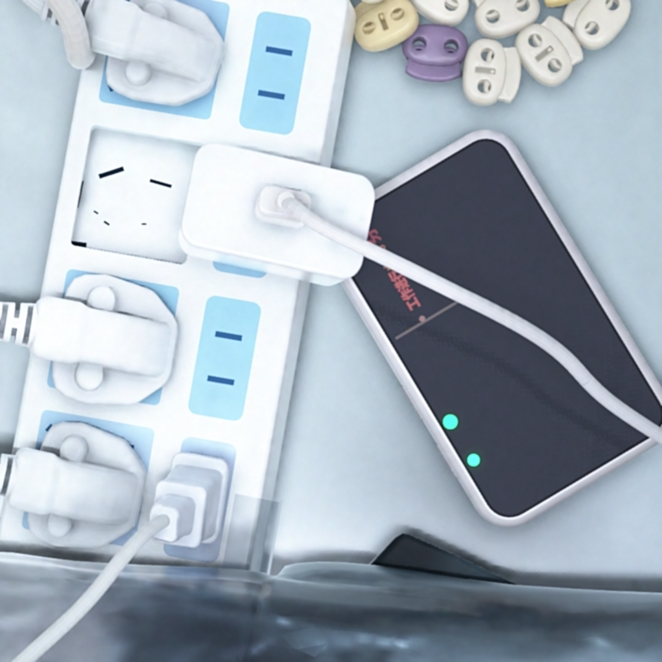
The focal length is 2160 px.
What's the distance from my viewpoint to the white cord lock at pixel 507,86?
a. 63.9 cm
b. 100.4 cm
a. 63.9 cm

What distance separates the white cables at pixel 65,11 from the camera?
a. 57.1 cm
b. 123.7 cm
a. 57.1 cm

distance from the spot at 337,215 to the white cables at pixel 65,11?
a. 9.0 cm
b. 14.6 cm
c. 23.6 cm
a. 9.0 cm

What's the distance from my viewpoint to the spot at 202,445?
a. 28.9 cm
b. 61.0 cm
c. 42.0 cm
d. 19.9 cm
b. 61.0 cm

In this picture, how far from the camera is the spot at 75,37?
a. 57.9 cm
b. 106.9 cm
c. 197.4 cm
a. 57.9 cm

Depth to the spot at 337,215, please.
a. 80.1 cm
b. 113.7 cm
c. 56.5 cm
c. 56.5 cm

depth from camera for the spot at 432,40
a. 45.4 cm
b. 63.9 cm
c. 22.9 cm
d. 32.3 cm
b. 63.9 cm

what is distance of the spot at 508,189 to the camera
a. 248.2 cm
b. 124.4 cm
c. 495.1 cm
d. 62.3 cm
d. 62.3 cm

